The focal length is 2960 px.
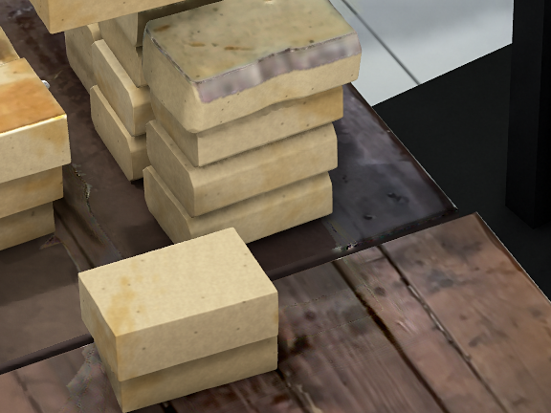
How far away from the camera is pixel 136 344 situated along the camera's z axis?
226.5cm

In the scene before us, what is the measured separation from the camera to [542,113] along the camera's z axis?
124.02 inches

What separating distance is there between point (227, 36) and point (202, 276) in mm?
204

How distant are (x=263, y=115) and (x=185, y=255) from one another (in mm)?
145

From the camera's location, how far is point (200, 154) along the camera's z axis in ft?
7.812

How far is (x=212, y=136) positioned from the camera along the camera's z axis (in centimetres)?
237.6

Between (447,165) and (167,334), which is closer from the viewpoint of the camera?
(167,334)

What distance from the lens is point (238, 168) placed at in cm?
241.1

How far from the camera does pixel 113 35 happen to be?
8.201 feet

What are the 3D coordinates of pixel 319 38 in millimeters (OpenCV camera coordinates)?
(35, -134, 2366)

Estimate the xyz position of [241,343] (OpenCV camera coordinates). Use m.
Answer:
(-0.026, 0.107, 2.309)

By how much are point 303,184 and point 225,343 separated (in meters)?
0.215

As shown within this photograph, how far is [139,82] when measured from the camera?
97.20 inches

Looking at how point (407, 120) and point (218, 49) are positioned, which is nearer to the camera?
point (218, 49)

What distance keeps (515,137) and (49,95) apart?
3.031 ft

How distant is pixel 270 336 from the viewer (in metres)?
2.316

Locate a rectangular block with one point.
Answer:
[198, 301]

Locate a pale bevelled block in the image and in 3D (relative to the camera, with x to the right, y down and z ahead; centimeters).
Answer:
(231, 79), at (-3.4, -10.0, 233.6)

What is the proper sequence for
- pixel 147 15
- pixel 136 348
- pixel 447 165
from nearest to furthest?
pixel 136 348 → pixel 147 15 → pixel 447 165
